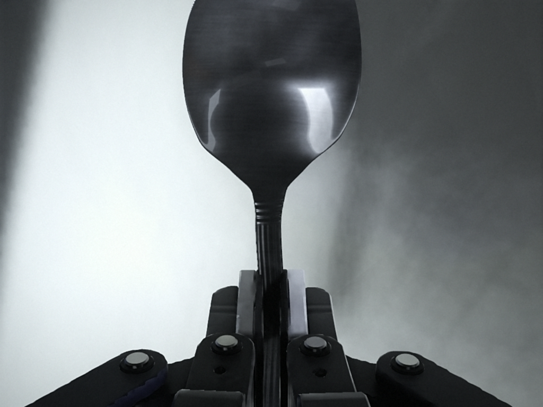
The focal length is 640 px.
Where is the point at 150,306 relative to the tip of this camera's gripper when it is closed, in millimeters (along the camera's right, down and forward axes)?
(-55, 20, 112)

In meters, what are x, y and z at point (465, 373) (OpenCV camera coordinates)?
(0.094, 0.082, 0.310)

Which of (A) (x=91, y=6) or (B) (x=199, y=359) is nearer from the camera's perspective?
(B) (x=199, y=359)

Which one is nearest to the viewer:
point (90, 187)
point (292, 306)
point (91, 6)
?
point (292, 306)

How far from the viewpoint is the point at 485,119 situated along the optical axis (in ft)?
0.882

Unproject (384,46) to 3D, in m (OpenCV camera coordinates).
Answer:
(0.045, -0.063, 0.258)

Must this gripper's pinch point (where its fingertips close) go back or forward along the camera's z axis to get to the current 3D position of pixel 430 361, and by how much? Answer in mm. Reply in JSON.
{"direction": "back", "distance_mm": 49}

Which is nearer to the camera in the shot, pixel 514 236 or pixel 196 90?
pixel 196 90

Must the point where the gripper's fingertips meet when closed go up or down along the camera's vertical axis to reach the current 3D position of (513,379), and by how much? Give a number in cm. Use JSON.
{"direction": "down", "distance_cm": 5.8}

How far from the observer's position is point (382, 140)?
0.271 metres

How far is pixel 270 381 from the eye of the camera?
0.190 metres

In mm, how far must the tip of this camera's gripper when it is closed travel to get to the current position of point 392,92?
121

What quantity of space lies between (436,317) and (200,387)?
0.650 ft

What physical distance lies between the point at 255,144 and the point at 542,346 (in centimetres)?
20.9

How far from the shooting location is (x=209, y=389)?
12.4 cm

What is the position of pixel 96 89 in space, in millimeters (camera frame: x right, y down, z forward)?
(-71, -46, 261)

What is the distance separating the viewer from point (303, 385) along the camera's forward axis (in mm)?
125

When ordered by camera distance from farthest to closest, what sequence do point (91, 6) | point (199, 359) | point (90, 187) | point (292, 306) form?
point (90, 187), point (91, 6), point (292, 306), point (199, 359)

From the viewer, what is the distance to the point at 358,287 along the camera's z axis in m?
0.293

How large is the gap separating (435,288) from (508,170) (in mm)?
62

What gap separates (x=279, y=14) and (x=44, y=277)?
0.622ft

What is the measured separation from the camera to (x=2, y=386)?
12.05 inches

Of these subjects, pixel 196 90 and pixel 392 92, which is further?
pixel 392 92

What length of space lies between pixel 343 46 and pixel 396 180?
13.0 centimetres

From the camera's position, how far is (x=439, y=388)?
12.4 cm

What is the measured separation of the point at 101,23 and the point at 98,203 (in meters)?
0.075

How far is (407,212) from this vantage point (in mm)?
282
